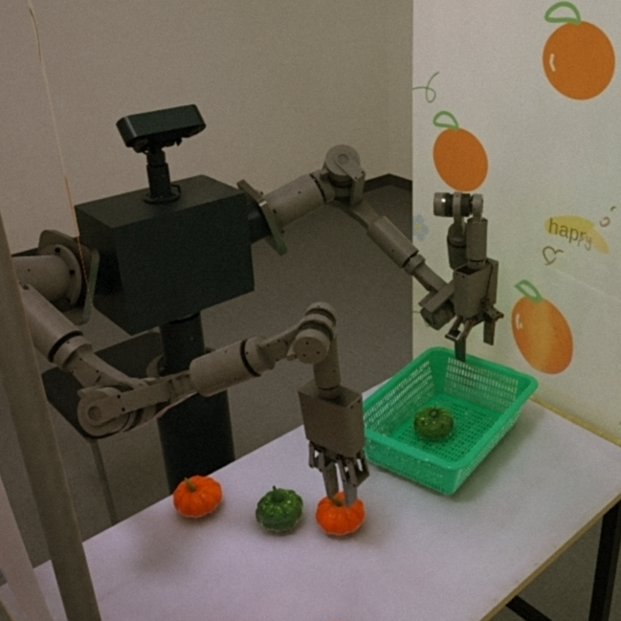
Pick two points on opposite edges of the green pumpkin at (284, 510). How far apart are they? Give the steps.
Actual size ≈ 8.1 cm
Opposite edges: (257, 504), (302, 515)
Size in the image = √((302 - 257)² + (515 - 504)²) = 46 px
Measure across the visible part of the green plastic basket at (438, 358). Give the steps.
Actual size ≈ 25.4 cm
Opposite edges: (398, 372), (488, 451)
Size in the image = √((488 - 398)² + (451 - 372)²) = 120 px
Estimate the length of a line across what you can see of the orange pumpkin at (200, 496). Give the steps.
Actual size ≈ 8.4 cm
Opposite edges: (173, 496), (221, 496)
Size in the image = 221 - 173 = 48 px
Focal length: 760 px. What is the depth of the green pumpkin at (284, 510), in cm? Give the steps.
Depth = focal length × actual size / size in the image = 760 × 8.1 / 46 = 133.8 cm
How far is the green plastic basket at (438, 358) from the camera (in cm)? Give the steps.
Depth = focal length × actual size / size in the image = 760 × 25.4 / 120 = 160.9 cm
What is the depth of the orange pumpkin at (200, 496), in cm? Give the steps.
Depth = focal length × actual size / size in the image = 760 × 8.4 / 48 = 133.0 cm
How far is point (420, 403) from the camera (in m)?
1.65
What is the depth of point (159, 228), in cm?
138.0
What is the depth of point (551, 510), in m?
1.38
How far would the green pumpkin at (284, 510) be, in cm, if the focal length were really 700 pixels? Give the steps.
Depth = focal length × actual size / size in the image = 700 × 8.1 / 46 = 123.3 cm
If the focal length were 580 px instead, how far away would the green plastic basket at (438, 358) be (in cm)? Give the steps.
Depth = focal length × actual size / size in the image = 580 × 25.4 / 120 = 122.8 cm
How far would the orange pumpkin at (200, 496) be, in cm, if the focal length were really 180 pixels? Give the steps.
Depth = focal length × actual size / size in the image = 180 × 8.4 / 48 = 31.5 cm
